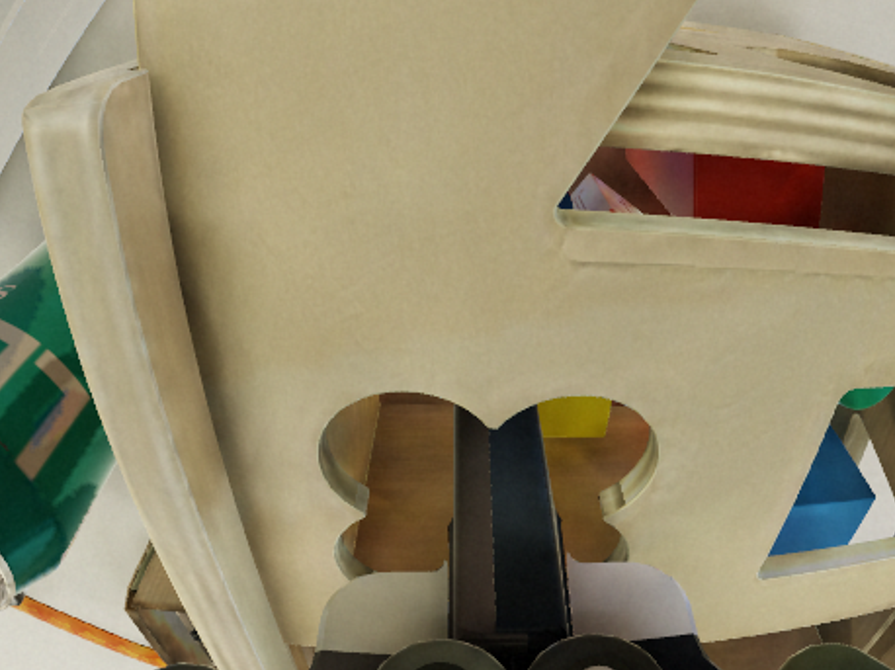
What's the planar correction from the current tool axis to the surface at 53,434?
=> You'd move 10.0cm left and 2.7cm down.
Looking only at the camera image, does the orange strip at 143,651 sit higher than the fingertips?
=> Nope.
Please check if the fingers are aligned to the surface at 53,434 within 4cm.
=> Nope.
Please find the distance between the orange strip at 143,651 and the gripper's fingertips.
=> The gap is 39.2cm.
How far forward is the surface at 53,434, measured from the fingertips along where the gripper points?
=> 2.6cm more.
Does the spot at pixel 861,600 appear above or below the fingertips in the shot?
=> In the shot, the spot at pixel 861,600 is below the fingertips.
